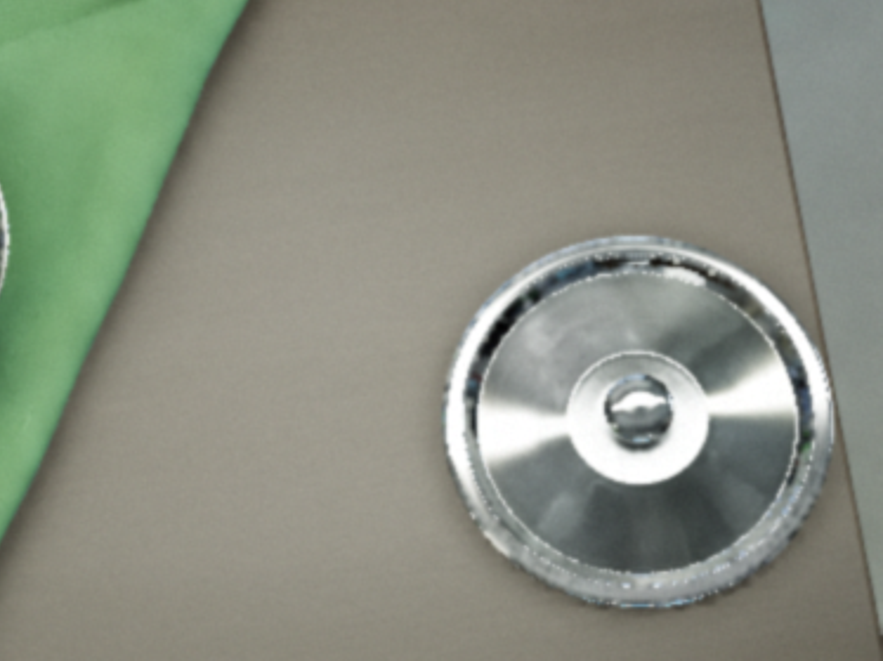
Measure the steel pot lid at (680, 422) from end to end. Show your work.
True size ≈ 9.9 cm
Edge pixels: (442, 422), (833, 422)
Apparent size = 833 - 442 = 391 px
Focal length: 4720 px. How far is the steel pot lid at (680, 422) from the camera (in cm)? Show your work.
Distance = focal length · true size / apparent size = 4720 · 9.9 / 391 = 119.5 cm
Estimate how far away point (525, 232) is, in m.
1.212
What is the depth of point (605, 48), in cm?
122.8
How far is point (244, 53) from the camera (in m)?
1.230
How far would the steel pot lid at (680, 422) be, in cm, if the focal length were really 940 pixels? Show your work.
Distance = focal length · true size / apparent size = 940 · 9.9 / 391 = 23.8 cm
